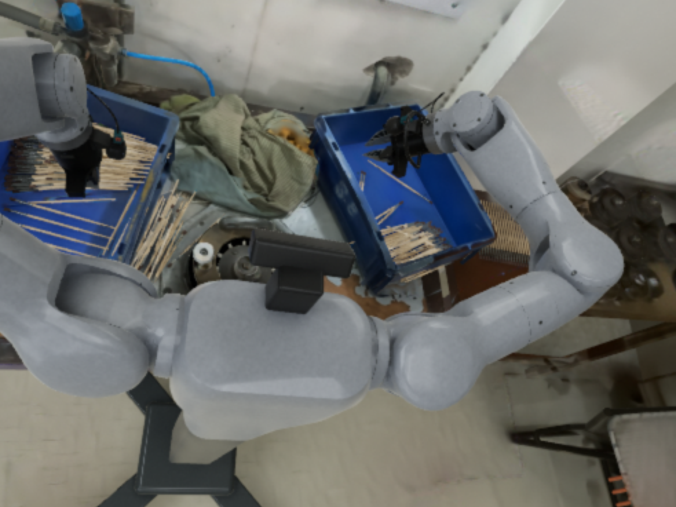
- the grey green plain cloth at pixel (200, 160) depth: 45.2 inches
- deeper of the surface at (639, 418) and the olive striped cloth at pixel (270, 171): The surface at (639, 418)
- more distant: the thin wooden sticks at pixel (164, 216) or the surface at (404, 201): The surface at (404, 201)
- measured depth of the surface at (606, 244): 29.2 inches
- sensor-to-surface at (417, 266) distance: 43.2 inches
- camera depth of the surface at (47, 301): 19.1 inches
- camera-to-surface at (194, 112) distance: 47.1 inches
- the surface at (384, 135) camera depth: 41.5 inches
